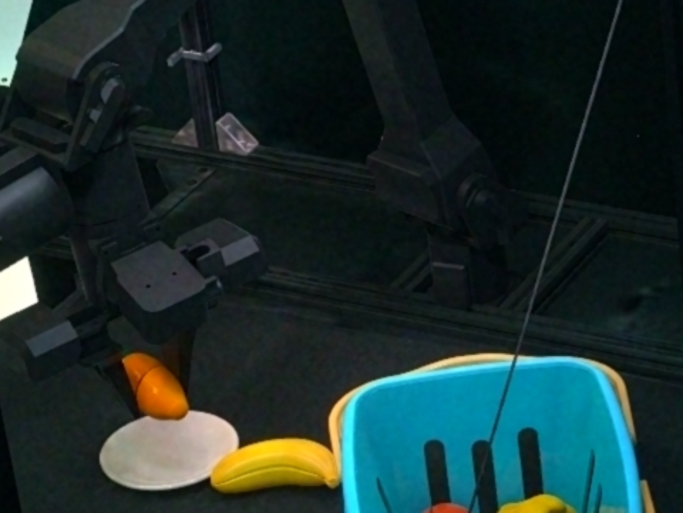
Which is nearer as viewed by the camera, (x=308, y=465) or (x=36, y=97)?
(x=36, y=97)

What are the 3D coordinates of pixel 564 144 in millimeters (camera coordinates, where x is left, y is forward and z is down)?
(-177, 2632, -89)

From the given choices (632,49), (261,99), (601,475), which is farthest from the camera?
(261,99)

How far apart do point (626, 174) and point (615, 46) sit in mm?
119

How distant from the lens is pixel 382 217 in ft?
8.635

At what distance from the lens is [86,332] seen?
2189mm

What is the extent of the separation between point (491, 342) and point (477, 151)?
14.7 centimetres

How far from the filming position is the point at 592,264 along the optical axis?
8.296ft

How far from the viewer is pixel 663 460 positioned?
228.1 centimetres

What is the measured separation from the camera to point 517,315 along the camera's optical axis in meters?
2.436

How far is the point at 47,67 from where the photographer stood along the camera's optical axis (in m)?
2.125

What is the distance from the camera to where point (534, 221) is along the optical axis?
2584 millimetres

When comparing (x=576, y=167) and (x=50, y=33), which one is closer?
(x=50, y=33)

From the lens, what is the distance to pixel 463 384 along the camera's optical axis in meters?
2.168

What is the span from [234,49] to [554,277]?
385 mm

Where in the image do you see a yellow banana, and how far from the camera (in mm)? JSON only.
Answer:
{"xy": [242, 462], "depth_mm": 2292}

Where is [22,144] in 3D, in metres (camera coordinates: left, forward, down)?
(0.208, 2.146, -0.073)

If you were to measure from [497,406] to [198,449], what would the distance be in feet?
0.909
